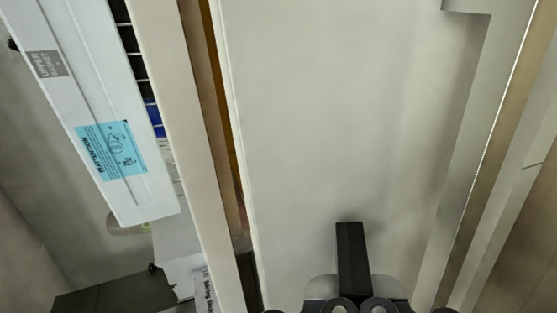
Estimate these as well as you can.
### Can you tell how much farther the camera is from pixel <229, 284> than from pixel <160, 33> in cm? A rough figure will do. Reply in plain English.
16 centimetres behind.

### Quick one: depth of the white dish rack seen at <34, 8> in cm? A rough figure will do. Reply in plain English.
That's 38 centimetres.

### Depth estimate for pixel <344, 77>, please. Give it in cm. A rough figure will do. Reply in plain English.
Roughly 9 centimetres.

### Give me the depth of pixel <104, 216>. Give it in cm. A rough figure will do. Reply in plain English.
About 103 centimetres.

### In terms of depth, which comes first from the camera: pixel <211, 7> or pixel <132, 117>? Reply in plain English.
Pretty sure it's pixel <211, 7>.

